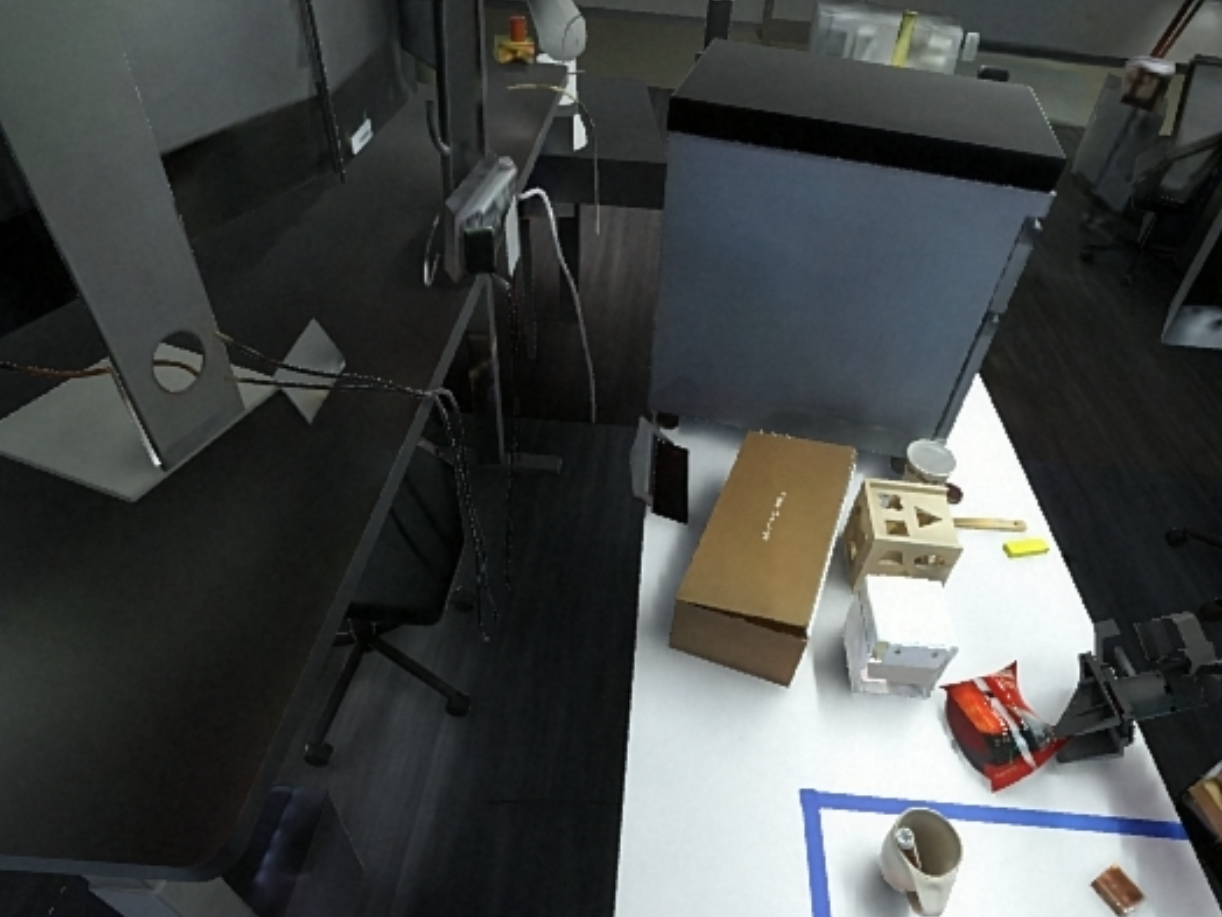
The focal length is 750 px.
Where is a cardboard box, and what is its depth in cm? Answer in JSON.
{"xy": [768, 614], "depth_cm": 103.0}
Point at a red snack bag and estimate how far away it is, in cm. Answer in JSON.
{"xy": [1013, 736], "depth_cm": 101.5}
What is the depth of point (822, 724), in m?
1.08
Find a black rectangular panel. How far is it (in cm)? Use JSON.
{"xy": [656, 458], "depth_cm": 142.7}
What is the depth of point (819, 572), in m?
1.08
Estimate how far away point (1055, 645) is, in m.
1.22
